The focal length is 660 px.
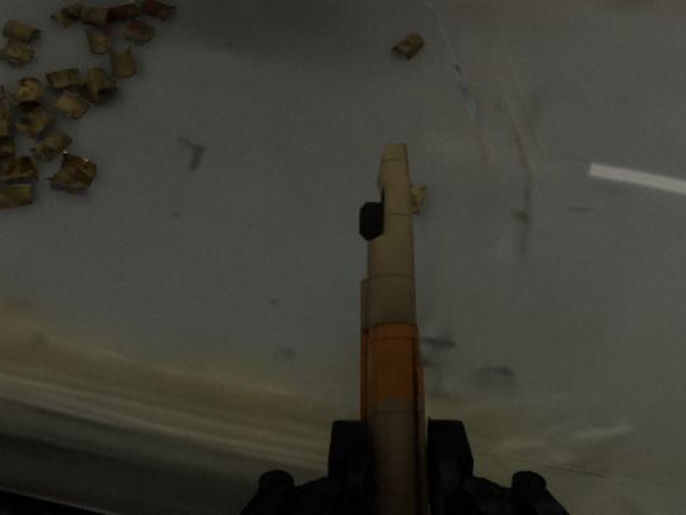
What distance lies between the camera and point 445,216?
0.959ft

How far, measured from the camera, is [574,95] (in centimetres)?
33.3

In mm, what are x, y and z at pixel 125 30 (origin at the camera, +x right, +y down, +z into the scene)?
(-111, -116, 342)

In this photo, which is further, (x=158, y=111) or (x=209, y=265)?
(x=158, y=111)

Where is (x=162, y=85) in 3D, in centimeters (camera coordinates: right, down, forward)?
(-8.7, -8.3, 32.5)

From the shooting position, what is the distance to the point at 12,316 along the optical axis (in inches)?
10.26

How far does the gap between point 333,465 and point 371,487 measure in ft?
0.051

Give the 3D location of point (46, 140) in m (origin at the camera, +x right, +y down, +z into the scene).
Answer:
(-0.131, -0.052, 0.299)

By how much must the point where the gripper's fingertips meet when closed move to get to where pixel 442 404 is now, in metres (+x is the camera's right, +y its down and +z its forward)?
(0.023, 0.008, 0.074)

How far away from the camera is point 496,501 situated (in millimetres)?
138

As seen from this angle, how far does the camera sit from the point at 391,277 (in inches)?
7.21

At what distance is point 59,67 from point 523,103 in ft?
0.748

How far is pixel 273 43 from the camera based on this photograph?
34.4 cm

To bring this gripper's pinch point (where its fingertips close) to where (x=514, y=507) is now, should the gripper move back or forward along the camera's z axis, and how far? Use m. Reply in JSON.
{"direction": "back", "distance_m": 0.034}

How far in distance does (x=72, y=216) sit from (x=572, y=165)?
225mm

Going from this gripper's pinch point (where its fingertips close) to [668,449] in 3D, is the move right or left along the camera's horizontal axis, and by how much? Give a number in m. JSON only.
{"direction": "right", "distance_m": 0.107}

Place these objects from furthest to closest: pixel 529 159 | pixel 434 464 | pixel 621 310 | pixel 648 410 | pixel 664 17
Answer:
pixel 664 17 > pixel 529 159 > pixel 621 310 > pixel 648 410 > pixel 434 464

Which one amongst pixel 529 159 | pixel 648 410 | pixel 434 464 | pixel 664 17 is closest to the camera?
pixel 434 464

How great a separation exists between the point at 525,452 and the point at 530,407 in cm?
1.7

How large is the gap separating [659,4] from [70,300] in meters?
0.346

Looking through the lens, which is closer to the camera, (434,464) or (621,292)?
(434,464)

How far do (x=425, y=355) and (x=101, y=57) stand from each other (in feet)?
0.715

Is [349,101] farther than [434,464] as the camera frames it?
Yes

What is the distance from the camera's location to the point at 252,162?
30.3cm

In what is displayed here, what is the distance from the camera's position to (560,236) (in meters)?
0.289

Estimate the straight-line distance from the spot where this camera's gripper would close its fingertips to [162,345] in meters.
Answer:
0.117

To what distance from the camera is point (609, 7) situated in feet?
1.212
